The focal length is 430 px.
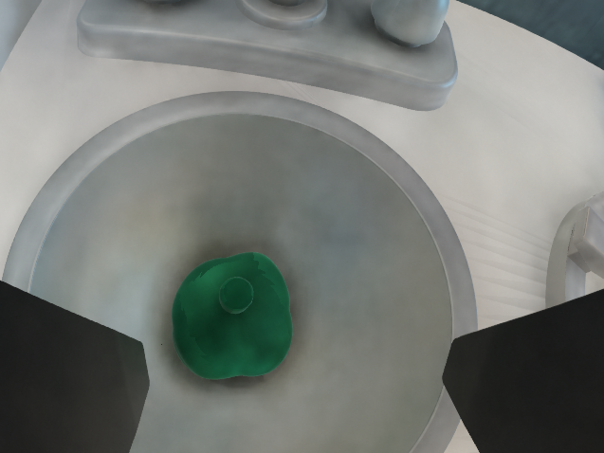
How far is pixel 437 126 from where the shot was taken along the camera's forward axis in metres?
0.17

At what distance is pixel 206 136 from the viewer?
0.16 m

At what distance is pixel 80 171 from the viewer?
0.13 metres

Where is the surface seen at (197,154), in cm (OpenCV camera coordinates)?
(-4.0, -2.9, 16.4)

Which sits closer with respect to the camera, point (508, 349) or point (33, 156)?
point (508, 349)

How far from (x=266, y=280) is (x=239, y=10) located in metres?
0.11

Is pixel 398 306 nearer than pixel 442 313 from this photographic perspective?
No

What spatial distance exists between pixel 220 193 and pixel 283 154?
3.2 cm

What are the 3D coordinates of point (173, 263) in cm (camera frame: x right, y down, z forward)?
(-5.5, 1.6, 18.1)

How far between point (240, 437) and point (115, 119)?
0.431 feet

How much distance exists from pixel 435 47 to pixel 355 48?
4.0 centimetres

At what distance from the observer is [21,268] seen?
0.12 m

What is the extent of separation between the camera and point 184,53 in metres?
0.15

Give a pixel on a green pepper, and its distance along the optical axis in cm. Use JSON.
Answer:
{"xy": [222, 298], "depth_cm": 14.6}

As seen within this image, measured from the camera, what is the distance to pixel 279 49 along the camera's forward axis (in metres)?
0.15

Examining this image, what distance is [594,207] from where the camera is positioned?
0.17 meters

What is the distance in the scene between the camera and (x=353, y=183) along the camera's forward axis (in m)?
0.17

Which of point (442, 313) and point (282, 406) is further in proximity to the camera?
point (282, 406)
